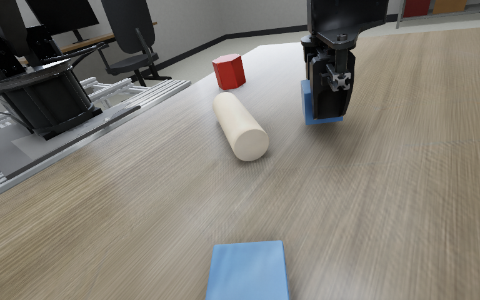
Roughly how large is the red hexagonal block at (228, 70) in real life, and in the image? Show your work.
Physical span ≈ 5.3 cm
Edge pixels: (225, 55), (232, 88)
Apparent span = √((232 − 225)² + (88 − 55)²) = 34 px
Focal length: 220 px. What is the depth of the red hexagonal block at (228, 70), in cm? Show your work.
Distance = focal length × physical span / apparent span = 220 × 5.3 / 34 = 34.3 cm
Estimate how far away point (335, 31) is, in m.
0.142
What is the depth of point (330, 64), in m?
0.146
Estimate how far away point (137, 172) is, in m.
0.211
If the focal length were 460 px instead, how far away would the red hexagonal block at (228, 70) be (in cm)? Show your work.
Distance = focal length × physical span / apparent span = 460 × 5.3 / 34 = 71.7 cm
